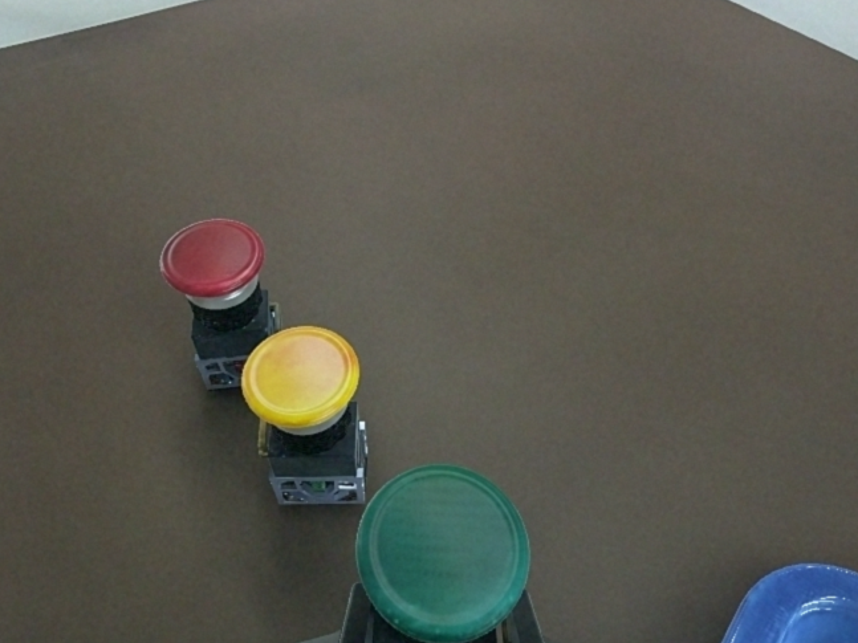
Input: the yellow button at [320, 434] how wide
Output: 4 centimetres
Input: Find the real distance, not the image one, between the red button at [219, 273] and the yellow button at [320, 434].
Output: 7 centimetres
Input: As seen in the photo, which lies farther from the camera: the green button at [464, 541] or the red button at [219, 273]?
Output: the red button
